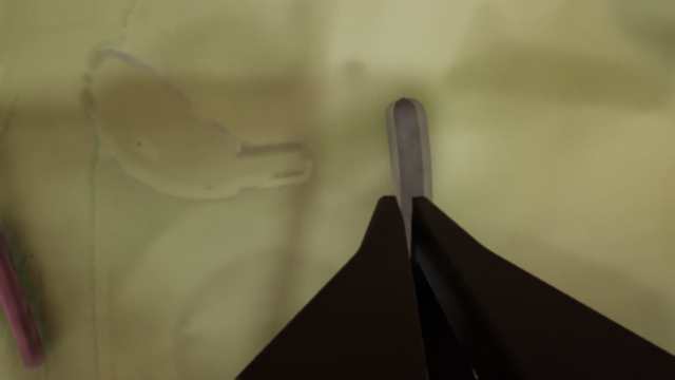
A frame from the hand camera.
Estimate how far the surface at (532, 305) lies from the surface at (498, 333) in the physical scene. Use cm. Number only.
0.9
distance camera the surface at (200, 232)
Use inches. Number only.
6.5
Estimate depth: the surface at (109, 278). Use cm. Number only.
16.9
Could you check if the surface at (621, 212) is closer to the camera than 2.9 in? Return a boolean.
False
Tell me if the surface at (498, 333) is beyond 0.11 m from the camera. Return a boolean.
False
